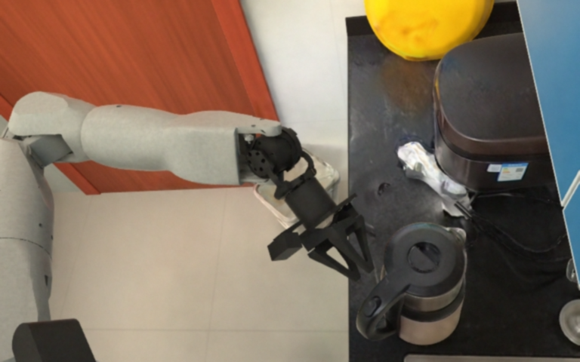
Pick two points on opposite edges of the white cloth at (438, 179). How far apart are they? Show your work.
True size ≈ 17.9 cm
Edges: (398, 148), (463, 199)
Size in the image = √((463 - 398)² + (199 - 148)²) = 83 px
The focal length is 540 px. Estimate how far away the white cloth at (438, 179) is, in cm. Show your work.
Distance from the camera = focal length × true size / size in the image = 540 × 17.9 / 83 = 116.5 cm
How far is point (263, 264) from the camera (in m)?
2.017
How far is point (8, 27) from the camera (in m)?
1.470
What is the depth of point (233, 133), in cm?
76.4
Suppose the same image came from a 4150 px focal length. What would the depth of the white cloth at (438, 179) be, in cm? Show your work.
Distance from the camera = focal length × true size / size in the image = 4150 × 17.9 / 83 = 895.0 cm
